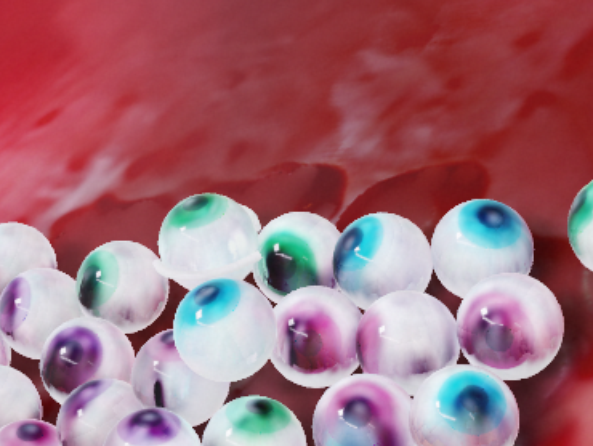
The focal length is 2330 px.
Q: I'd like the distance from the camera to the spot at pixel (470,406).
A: 38.2 cm
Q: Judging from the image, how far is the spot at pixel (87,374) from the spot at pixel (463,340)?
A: 8.3 cm
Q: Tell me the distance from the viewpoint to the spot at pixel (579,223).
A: 40.0 cm
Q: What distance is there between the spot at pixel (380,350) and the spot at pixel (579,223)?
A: 4.1 cm
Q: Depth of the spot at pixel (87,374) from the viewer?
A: 44.2 cm
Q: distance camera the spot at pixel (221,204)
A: 42.8 cm
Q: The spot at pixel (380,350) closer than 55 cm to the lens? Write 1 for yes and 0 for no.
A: 1
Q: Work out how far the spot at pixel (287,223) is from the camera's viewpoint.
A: 43.6 cm
